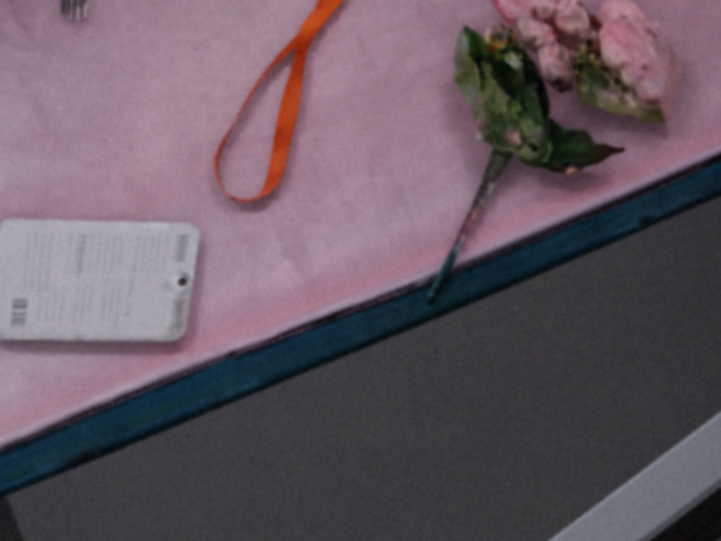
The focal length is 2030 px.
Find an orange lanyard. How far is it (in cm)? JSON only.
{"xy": [304, 36], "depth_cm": 184.2}
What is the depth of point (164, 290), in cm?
177.1
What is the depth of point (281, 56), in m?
1.836
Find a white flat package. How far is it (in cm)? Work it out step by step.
Pixel: (38, 284)
Endpoints: (92, 341), (94, 221)
Size in pixels = √((94 − 92)² + (341 − 221)²) = 120 px
Actual size ≈ 10.9 cm
Distance from the camera = focal length × actual size ÷ size in pixels = 2030 × 10.9 ÷ 120 = 184.4 cm
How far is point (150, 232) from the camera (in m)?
1.788
